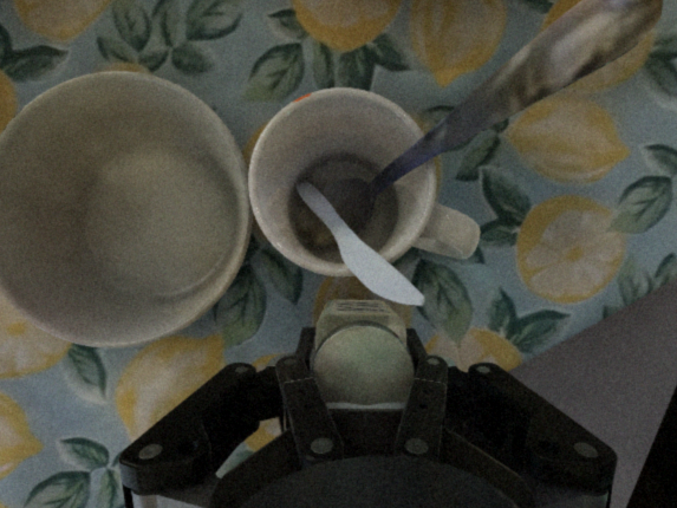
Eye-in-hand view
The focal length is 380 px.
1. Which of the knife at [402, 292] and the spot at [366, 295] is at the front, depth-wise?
the knife at [402, 292]
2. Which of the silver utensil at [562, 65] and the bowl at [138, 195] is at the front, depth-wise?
the silver utensil
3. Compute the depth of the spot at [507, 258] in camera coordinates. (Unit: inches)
It's roughly 10.4 inches from the lens.
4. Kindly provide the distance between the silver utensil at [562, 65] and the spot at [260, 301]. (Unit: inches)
Just about 8.3 inches.
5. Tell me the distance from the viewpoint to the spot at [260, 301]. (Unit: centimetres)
Estimated at 26.3 centimetres.
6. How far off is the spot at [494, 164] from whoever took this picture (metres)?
That's 0.265 metres.
